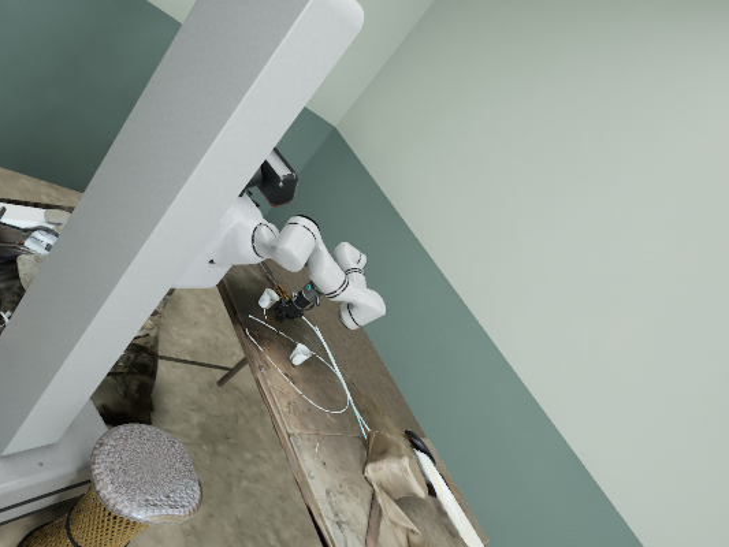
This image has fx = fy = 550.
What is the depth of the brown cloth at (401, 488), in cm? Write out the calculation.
True size ≈ 13.4 cm
Opposite edges: (379, 501), (423, 477)
Size in the image = √((423 − 379)² + (501 − 477)²) = 50 px
Depth = focal length × true size ÷ size in the image = 550 × 13.4 ÷ 50 = 147.4 cm
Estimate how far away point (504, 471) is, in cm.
222.2
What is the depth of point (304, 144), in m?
3.296
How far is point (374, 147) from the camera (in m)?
3.047
